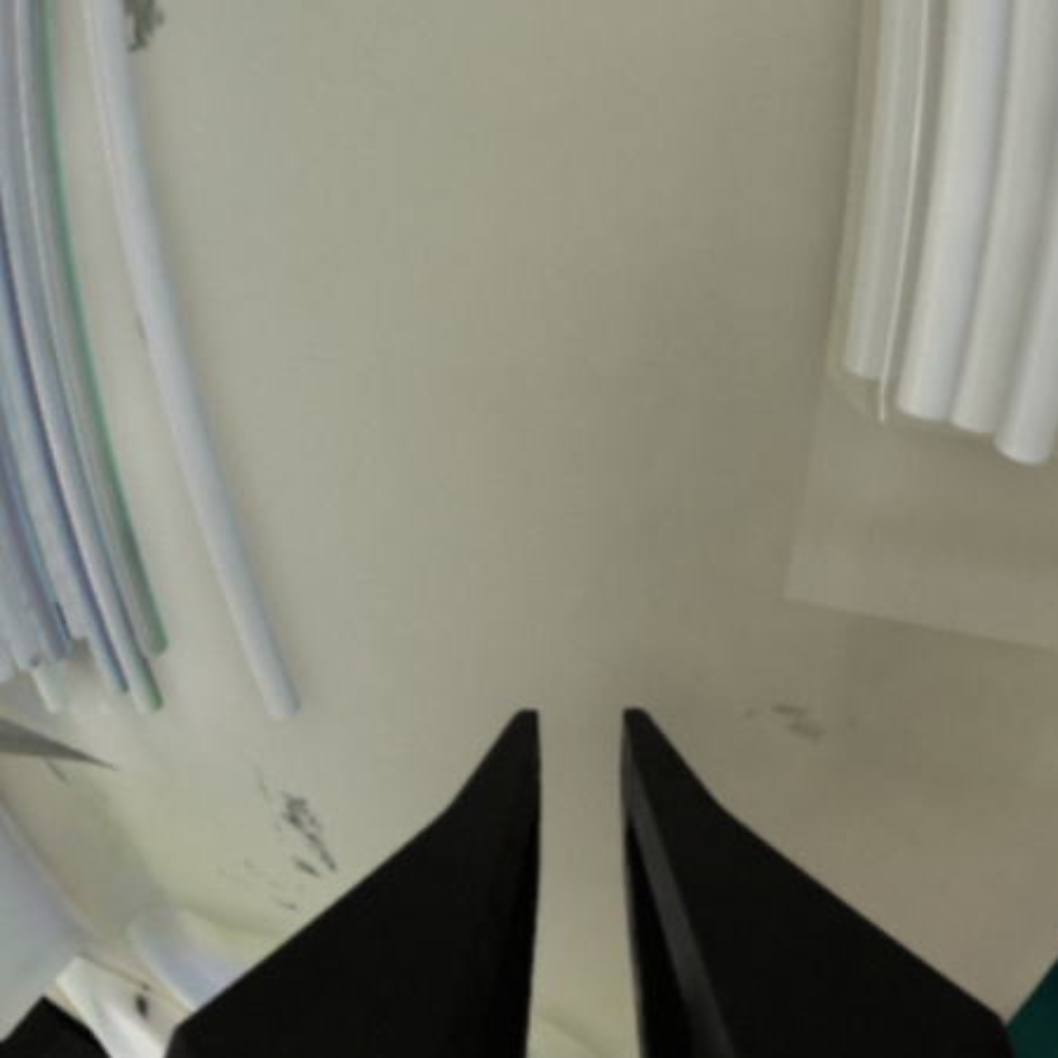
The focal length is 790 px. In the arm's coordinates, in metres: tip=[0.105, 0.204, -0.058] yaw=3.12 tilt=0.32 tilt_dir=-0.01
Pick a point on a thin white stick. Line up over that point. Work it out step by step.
Thin white stick: pixel (233, 584)
Going straight down, the gripper lands at: (625, 645)
Gap right in the image ~ -0.081 m
Gap up in the image ~ 0.000 m
Image right, in the arm's axes = (cos(yaw), sin(yaw)) = (cos(3.12), sin(3.12)) = (-1.000, 0.022)
Image up, in the arm's axes = (-sin(yaw), cos(yaw)) = (-0.022, -1.000)
Move = gap right * image right + gap up * image up = -0.081 * (-1.000, 0.022) + 0.000 * (-0.022, -1.000) = (0.081, -0.002) m
Goal = tip + move = (0.105, 0.204) + (0.081, -0.002) = (0.186, 0.202) m
Distance to move = sqrt(0.081**2 + (-0.002)**2) = 0.081 m
Lined up before the move (within 0.02 m)? 0.081 >= 0.02, so no
